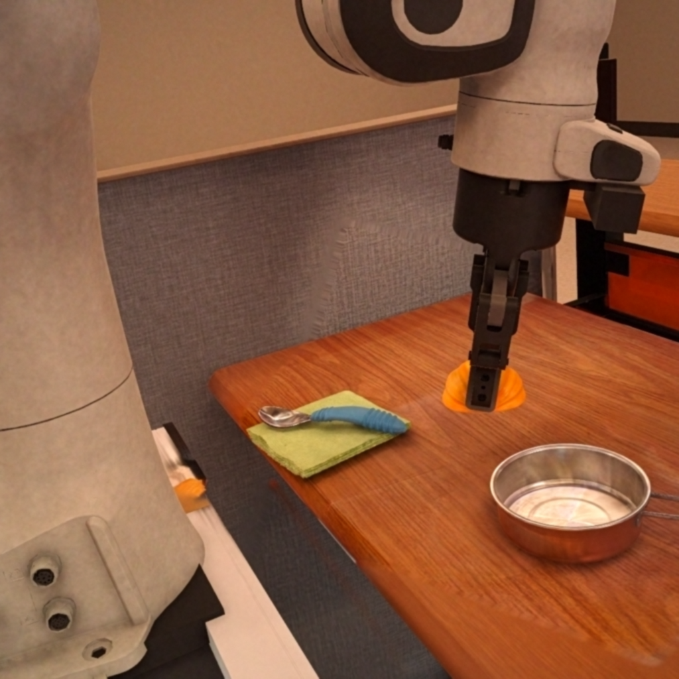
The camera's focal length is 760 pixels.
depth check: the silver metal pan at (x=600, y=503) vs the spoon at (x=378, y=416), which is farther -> Between the silver metal pan at (x=600, y=503) and the spoon at (x=378, y=416), the greater distance from the camera belongs to the spoon.
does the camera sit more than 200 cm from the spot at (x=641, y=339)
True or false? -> False.
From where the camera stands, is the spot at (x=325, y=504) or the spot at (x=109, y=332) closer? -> In this photo, of the spot at (x=325, y=504) and the spot at (x=109, y=332), the one closer to the camera is the spot at (x=109, y=332).
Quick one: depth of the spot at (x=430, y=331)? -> From the lens, the spot at (x=430, y=331) is about 84.8 cm away.
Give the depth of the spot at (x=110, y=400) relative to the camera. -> From where the picture was taken, the spot at (x=110, y=400) is about 42.9 cm away.
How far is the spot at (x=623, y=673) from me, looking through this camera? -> The estimated depth of the spot at (x=623, y=673) from the camera is 38.4 cm.
